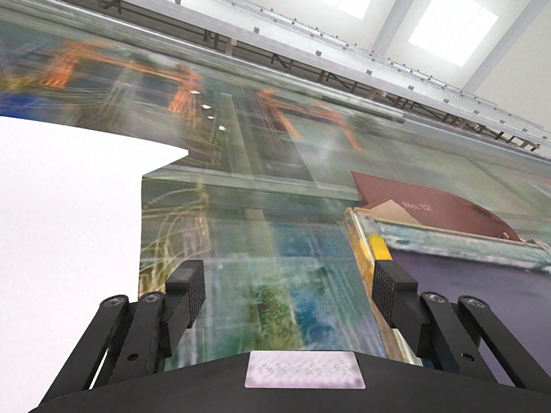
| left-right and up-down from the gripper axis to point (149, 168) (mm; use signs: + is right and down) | (-191, -29) |
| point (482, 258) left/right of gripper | right |
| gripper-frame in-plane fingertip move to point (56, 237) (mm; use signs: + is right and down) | (-223, 31) |
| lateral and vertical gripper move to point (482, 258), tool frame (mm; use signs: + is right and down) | (324, 112) |
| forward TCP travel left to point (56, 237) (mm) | 139 |
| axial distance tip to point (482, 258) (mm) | 269 |
